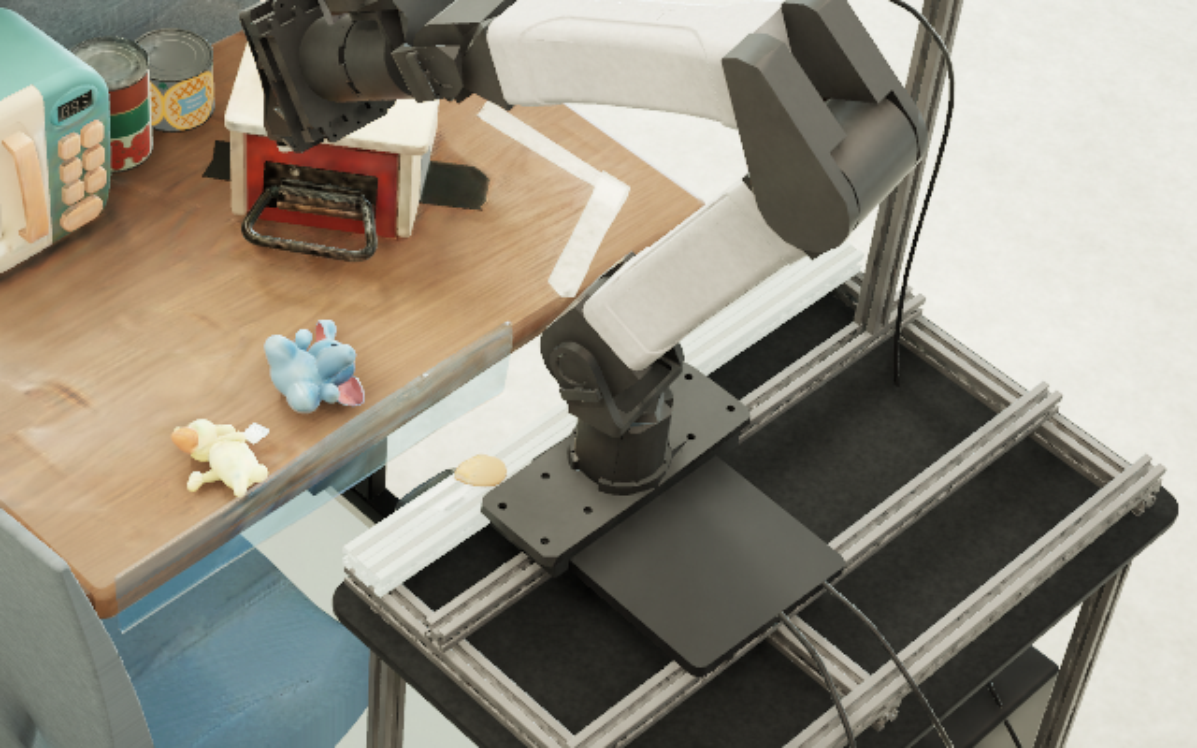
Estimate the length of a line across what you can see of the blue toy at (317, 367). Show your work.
Actual size ≈ 6.2 cm
Endpoints: (271, 379), (355, 359)
Apparent size = sqrt((355 - 271)^2 + (379 - 359)^2) = 86 px
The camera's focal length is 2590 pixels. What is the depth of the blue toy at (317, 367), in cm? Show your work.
Distance = focal length * actual size / apparent size = 2590 * 6.2 / 86 = 186.7 cm
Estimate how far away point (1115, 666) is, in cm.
255.1
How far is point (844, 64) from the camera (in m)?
1.450
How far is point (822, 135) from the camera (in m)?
1.420
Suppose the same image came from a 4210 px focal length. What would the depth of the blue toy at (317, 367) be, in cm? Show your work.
Distance = focal length * actual size / apparent size = 4210 * 6.2 / 86 = 303.5 cm
